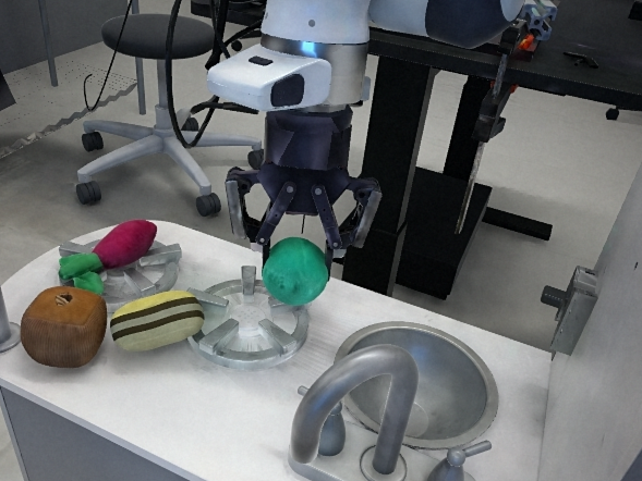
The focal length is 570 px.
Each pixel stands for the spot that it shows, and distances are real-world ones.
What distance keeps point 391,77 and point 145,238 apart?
1.265ft

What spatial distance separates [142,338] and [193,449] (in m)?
0.12

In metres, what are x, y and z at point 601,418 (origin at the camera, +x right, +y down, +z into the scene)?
(0.176, 0.112, 0.361)

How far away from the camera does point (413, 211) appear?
1.49 meters

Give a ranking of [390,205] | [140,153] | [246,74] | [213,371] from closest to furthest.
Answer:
[246,74]
[213,371]
[390,205]
[140,153]

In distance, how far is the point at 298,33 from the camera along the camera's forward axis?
0.42 meters

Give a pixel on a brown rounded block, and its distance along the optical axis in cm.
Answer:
(80, 322), 52.0 cm

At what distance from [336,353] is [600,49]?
518 millimetres

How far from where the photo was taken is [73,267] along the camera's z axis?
593mm

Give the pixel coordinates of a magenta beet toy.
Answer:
[142,232]

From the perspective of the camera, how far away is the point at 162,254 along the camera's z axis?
2.173 ft

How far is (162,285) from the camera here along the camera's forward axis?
63.6cm

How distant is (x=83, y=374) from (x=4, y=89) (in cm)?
133.3

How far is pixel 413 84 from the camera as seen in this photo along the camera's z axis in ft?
2.48

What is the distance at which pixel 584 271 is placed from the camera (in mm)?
519

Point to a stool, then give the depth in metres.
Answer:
(152,42), 1.454 metres

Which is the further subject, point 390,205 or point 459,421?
point 390,205

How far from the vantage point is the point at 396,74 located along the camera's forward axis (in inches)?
29.90

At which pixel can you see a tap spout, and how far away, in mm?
(403, 391), 401 mm

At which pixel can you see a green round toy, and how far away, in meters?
(299, 273), 0.527 meters

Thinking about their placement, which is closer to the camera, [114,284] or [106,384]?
[106,384]

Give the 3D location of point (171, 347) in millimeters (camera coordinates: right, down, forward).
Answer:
(-151, 109, 575)
